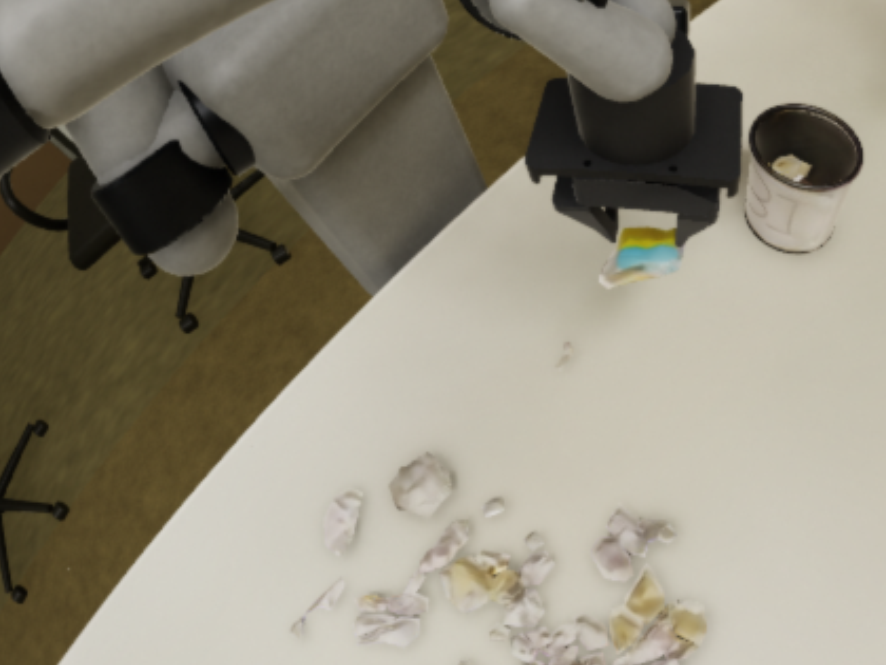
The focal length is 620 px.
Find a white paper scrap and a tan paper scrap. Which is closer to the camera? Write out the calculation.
White paper scrap: pixel (418, 490), depth ≈ 48.1 cm
Tan paper scrap: pixel (638, 600), depth ≈ 42.9 cm
Comparison: 42.9 < 48.1
Answer: tan paper scrap
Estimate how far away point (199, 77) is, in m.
0.317
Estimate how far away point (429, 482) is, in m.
0.481
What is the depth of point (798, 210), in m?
0.435
